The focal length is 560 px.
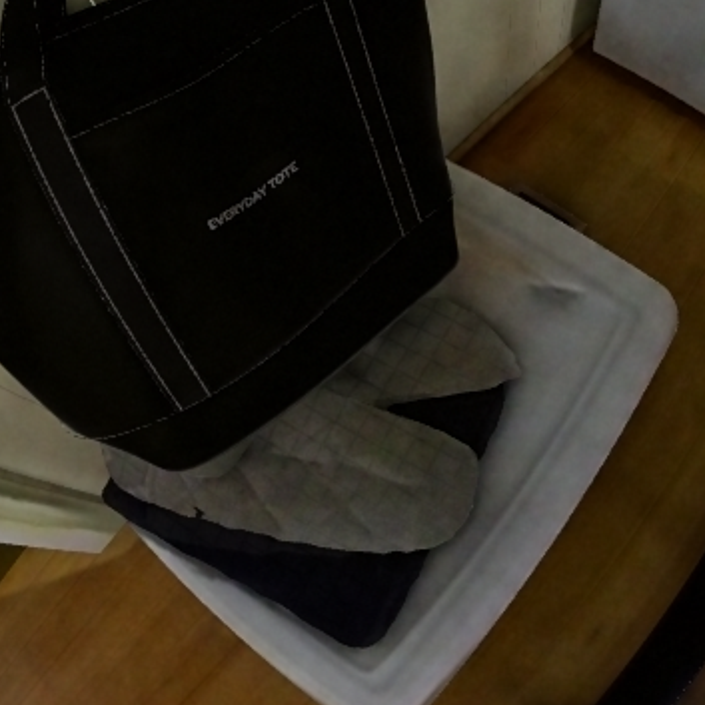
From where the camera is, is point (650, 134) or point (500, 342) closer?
point (500, 342)

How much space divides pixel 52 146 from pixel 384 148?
0.260m

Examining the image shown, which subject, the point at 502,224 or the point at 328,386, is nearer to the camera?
the point at 328,386

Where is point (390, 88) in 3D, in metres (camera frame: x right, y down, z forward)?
(0.028, -0.220, 0.430)

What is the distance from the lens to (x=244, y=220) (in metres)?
0.393

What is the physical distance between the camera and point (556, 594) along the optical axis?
588 mm

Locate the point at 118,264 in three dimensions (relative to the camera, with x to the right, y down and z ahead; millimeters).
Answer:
(-151, -54, 334)

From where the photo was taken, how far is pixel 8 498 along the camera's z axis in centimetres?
49.6

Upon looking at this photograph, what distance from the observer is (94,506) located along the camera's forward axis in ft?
2.076

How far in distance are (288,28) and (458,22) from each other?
348 millimetres

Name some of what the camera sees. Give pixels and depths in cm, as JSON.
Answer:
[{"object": "black bag", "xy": [136, 280], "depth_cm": 34.3}, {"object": "white plastic bin lid", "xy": [556, 304], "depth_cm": 57.5}]

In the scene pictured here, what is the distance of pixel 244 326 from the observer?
16.06 inches

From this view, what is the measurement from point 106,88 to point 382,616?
0.488 metres

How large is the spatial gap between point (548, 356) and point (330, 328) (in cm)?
23.9

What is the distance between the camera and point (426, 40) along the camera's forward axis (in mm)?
467

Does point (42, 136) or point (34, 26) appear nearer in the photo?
point (34, 26)

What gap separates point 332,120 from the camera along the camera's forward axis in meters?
0.402

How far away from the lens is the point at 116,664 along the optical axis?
2.126ft
